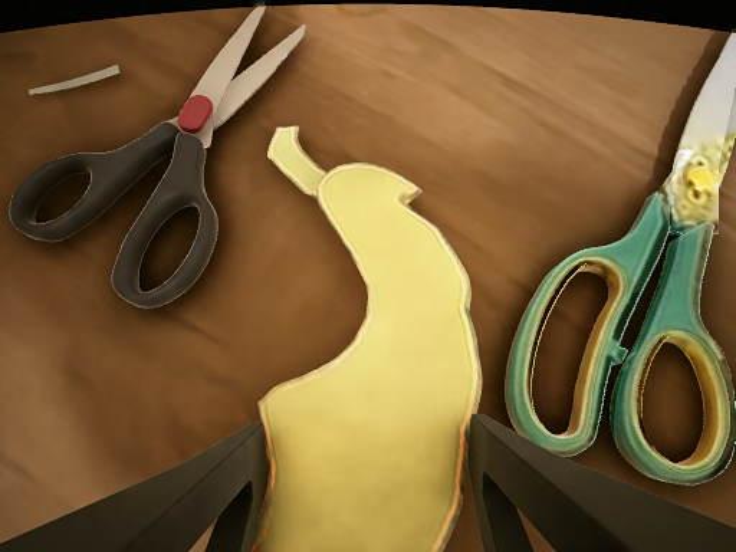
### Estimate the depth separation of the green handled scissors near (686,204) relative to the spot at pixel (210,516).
0.091 m.

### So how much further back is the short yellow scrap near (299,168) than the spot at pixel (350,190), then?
0.040 m.

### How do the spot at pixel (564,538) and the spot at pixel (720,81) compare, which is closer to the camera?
The spot at pixel (564,538).

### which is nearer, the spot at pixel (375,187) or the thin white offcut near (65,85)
The spot at pixel (375,187).

